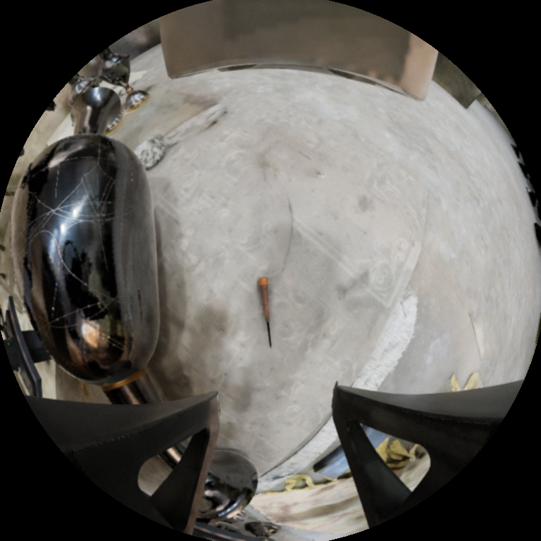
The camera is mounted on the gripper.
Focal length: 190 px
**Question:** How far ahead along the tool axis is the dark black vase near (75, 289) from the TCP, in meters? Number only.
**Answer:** 0.021

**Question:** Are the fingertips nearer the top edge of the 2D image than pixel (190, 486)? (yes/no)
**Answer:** Yes

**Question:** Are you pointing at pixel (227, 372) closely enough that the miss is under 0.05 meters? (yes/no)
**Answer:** No

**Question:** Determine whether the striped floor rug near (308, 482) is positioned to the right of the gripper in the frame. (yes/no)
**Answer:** Yes

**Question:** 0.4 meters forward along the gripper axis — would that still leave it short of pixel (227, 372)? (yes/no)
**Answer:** No

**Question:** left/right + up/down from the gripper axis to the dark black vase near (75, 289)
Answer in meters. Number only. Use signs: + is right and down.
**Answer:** [-0.156, -0.044]

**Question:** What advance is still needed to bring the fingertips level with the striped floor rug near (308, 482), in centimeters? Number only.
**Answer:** 17.9

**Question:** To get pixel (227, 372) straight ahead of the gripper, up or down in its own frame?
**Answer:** down

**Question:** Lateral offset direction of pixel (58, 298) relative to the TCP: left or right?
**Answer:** left

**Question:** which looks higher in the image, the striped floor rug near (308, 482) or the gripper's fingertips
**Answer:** The gripper's fingertips

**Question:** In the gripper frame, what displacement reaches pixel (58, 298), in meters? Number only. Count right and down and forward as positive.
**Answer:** [-0.169, -0.036, 0.010]

